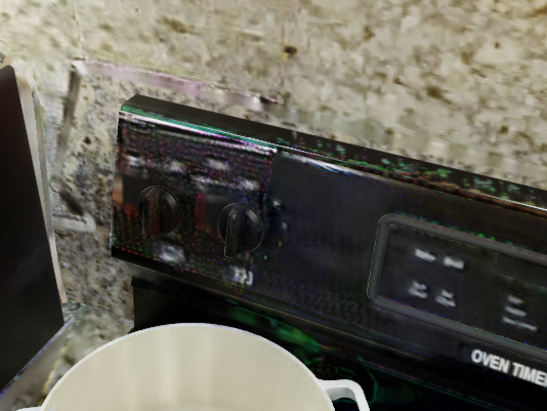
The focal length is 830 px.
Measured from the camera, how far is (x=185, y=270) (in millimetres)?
766

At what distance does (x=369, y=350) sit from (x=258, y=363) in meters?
0.100

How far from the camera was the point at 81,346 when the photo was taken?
983mm

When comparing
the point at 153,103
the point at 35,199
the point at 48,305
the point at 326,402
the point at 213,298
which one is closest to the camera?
the point at 326,402

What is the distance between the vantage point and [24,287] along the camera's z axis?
89.8 cm

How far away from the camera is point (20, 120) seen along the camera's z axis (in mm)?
835

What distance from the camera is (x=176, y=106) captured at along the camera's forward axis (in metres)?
0.751

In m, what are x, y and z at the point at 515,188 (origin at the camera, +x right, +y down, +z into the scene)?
(0.186, -0.013, 0.642)

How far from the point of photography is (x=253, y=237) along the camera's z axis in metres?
0.698

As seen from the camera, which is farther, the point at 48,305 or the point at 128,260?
the point at 48,305

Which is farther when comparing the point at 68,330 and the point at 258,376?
the point at 68,330

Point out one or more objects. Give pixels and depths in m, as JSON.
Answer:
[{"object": "burner knob", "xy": [234, 222], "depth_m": 0.684}]

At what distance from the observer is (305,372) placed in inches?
28.15

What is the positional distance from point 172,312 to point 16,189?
0.204m

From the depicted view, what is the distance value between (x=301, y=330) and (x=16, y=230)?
319mm

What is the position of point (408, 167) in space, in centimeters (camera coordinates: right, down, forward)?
(10.7, -3.0, 66.5)

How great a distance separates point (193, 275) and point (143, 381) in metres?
0.110

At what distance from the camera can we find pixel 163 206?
2.361ft
